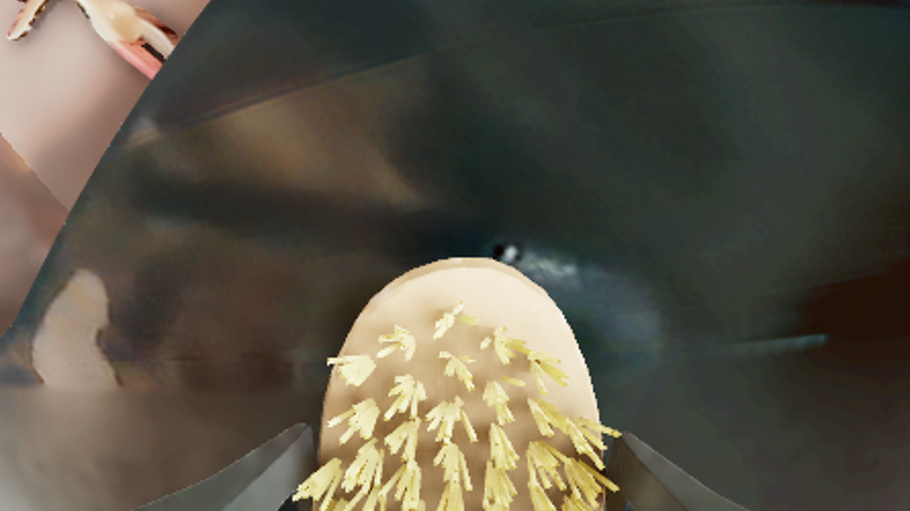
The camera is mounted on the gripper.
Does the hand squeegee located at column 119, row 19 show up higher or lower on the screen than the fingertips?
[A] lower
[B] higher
[B]
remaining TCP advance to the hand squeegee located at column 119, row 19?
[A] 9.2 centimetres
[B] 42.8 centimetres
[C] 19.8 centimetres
[C]
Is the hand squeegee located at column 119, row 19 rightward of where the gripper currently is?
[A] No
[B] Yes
[A]
